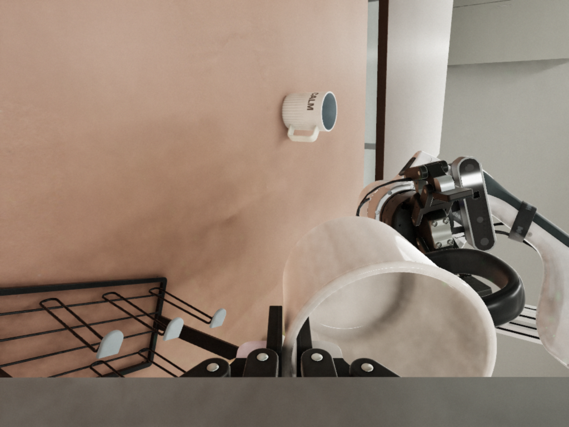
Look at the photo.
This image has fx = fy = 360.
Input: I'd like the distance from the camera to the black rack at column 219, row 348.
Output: 47.8 cm
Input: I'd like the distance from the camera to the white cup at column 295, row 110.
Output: 74.4 cm
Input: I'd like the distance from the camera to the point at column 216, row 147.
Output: 61.1 cm
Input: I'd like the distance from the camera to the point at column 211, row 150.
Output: 60.0 cm
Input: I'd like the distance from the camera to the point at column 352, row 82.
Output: 107.5 cm
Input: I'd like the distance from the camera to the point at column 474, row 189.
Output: 44.7 cm
